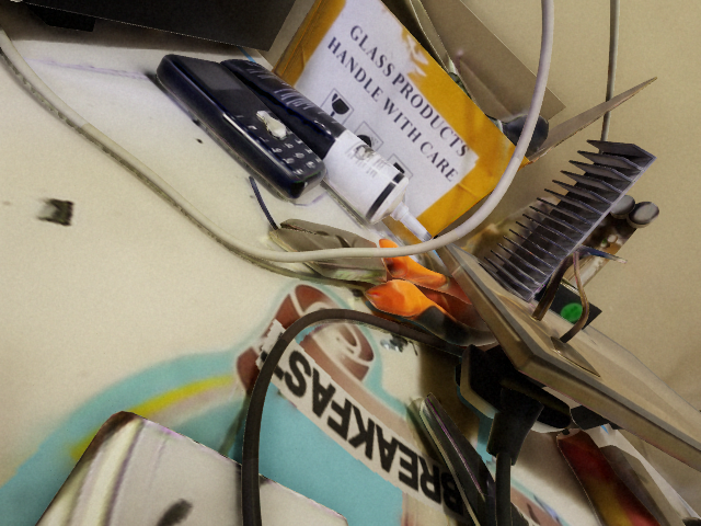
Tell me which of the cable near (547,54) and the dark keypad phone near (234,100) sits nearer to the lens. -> The cable.
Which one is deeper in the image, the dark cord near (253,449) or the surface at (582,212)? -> The surface at (582,212).
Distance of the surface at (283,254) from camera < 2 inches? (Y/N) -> N.
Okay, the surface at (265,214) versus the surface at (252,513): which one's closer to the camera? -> The surface at (252,513).
